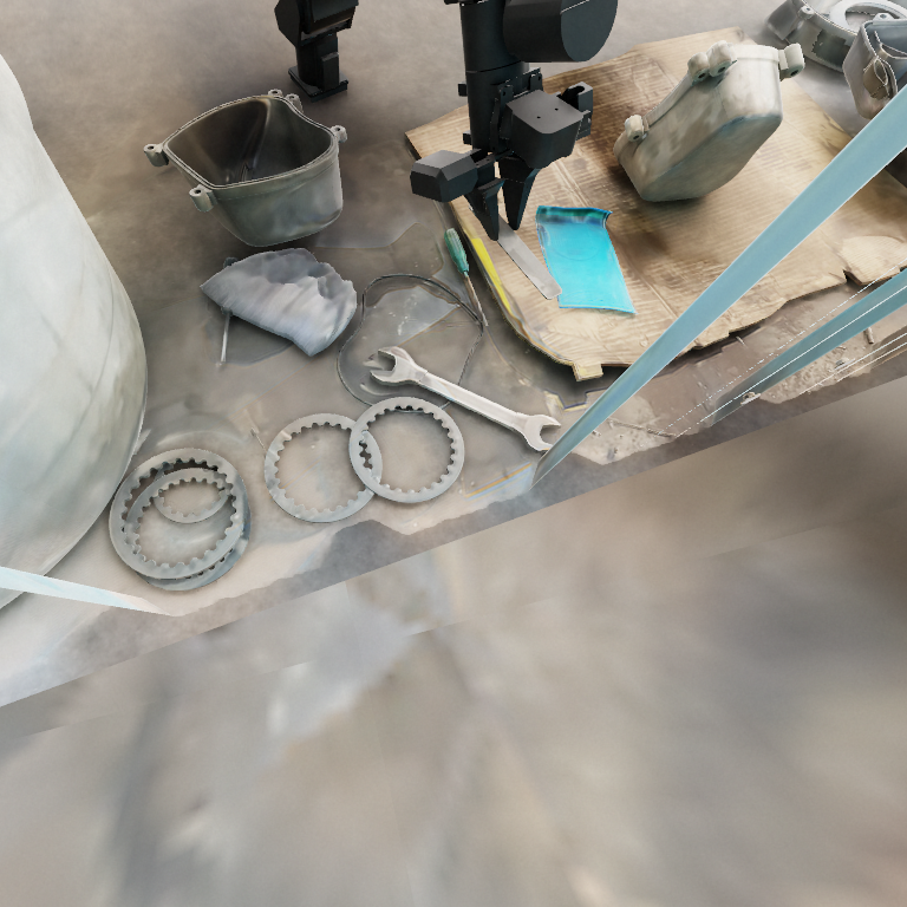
[request] In the real world, how wide is the grey metal component at (660, 156) (inches)?
[reply] 4.8
[request] How wide should I open the fingers to get around the grey rag (inches)?
[reply] 5.6
[request] Between the toothed metal ring at (348, 424) and the grey deep housing at (233, 174), what's closest to the camera?
[reply] toothed metal ring
